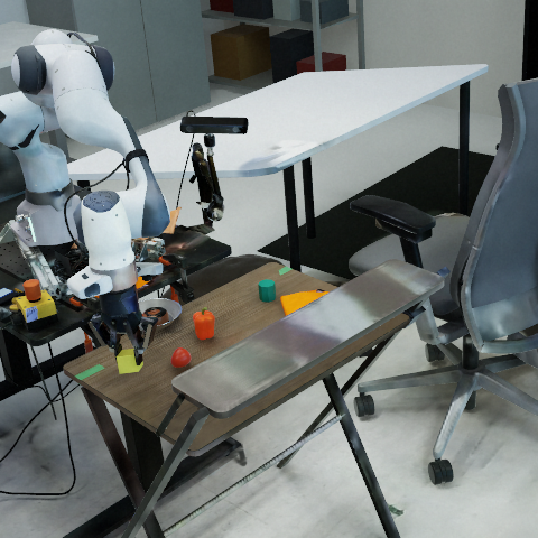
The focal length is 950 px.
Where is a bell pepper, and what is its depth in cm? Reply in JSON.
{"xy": [204, 324], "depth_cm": 205.5}
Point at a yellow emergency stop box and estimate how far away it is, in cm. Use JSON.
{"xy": [44, 314], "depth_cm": 216.9}
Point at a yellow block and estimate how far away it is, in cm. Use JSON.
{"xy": [126, 364], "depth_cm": 190.1}
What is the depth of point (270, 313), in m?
2.165
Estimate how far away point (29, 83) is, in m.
1.975
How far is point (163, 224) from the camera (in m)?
1.860
